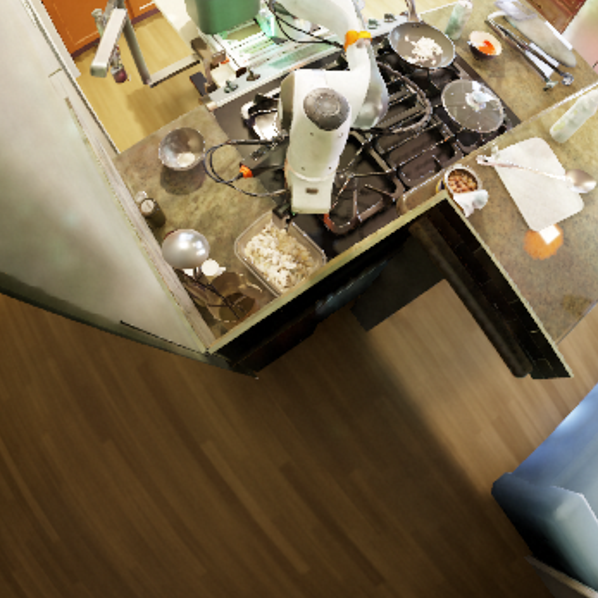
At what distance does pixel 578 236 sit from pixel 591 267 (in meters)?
0.08

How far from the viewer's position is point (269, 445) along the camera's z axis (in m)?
1.80

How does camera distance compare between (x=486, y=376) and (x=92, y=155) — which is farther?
(x=486, y=376)

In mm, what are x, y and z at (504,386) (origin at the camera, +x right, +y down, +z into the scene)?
(980, 428, 1879)

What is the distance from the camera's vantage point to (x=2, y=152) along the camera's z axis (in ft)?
0.78

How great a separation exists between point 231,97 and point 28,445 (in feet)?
5.99

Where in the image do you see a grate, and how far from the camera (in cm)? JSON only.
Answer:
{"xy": [450, 138], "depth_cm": 104.7}

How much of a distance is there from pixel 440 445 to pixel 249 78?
167.8 centimetres

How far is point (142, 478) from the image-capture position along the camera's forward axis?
174.9 centimetres

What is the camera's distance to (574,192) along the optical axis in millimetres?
893

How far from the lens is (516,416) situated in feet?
6.07

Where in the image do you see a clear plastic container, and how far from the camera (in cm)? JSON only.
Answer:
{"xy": [242, 242], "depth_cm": 95.9}

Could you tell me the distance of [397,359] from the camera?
74.56 inches

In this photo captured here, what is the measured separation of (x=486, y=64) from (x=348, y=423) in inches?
60.10

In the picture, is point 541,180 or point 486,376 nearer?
point 541,180

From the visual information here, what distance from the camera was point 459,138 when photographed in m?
1.10

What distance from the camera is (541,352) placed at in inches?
29.27

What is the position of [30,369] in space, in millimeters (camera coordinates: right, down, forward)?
(-1328, 344, 1824)

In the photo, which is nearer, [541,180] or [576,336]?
[541,180]
